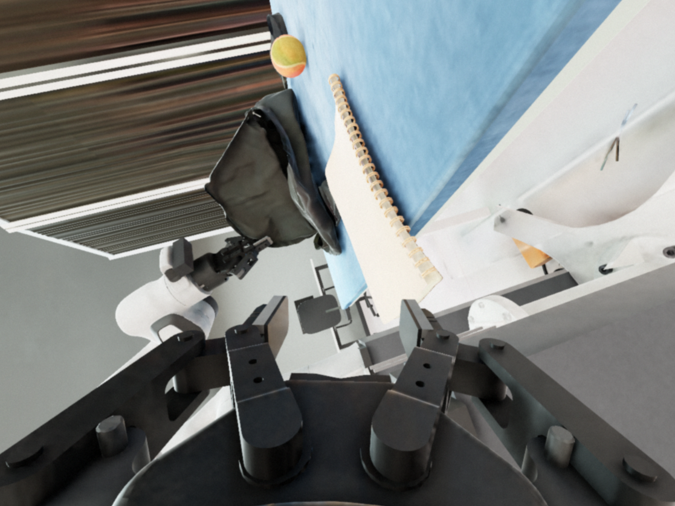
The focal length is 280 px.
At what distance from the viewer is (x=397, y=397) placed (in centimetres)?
6.4

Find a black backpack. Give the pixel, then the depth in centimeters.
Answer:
(258, 177), 55.9 centimeters

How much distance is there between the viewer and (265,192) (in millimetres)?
570

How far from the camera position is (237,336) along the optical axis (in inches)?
4.16

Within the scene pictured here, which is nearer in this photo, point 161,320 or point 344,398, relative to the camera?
point 344,398

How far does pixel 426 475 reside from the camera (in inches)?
2.10

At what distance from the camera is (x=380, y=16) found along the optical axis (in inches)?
6.20

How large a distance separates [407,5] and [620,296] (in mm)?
379

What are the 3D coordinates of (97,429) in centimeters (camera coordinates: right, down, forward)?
(-5.4, 4.0, 6.5)

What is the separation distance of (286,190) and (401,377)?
543 mm

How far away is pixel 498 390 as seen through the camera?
97 millimetres

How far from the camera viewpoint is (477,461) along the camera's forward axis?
57mm

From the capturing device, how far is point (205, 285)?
23.68 inches

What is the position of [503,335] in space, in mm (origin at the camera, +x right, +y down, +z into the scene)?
(191, 96, 310)

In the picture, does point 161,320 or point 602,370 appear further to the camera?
point 161,320

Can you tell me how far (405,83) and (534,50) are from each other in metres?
0.081

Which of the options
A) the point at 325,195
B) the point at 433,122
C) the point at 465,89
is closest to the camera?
the point at 465,89

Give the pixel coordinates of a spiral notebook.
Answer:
(381,245)

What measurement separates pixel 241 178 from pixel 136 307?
333 millimetres
